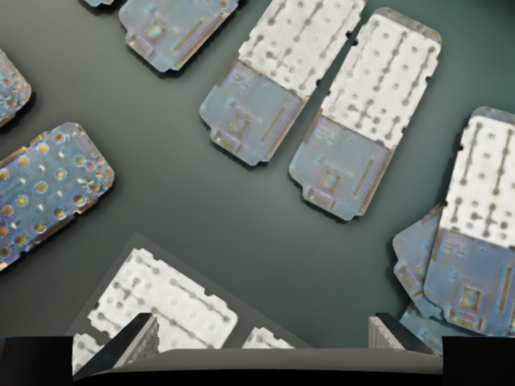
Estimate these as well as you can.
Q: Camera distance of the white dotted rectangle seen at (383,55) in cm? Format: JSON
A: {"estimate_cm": 19.6}
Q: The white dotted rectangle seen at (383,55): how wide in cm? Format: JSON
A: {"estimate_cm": 4.8}
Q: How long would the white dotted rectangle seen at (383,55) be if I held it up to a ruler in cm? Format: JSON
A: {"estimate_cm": 6.9}
